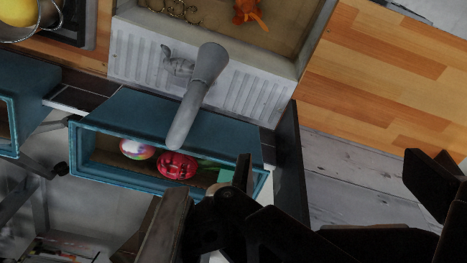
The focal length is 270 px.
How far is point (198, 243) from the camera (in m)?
0.10
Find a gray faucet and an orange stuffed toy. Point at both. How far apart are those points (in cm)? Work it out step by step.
Gray faucet: at (209, 52), depth ≈ 30.3 cm
Orange stuffed toy: at (244, 0), depth ≈ 46.4 cm
Difference in the image plane ≈ 12.3 cm
Depth difference = 46.4 - 30.3 = 16.1 cm
Distance = √(difference in the image plane² + depth difference²) = √(12.3² + 16.1²) = 20.3 cm
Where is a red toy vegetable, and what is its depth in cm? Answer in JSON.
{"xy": [189, 168], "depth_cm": 39.3}
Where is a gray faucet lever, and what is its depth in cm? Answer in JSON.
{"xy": [174, 65], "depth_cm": 42.7}
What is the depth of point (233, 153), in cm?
38.9
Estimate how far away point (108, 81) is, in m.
0.48
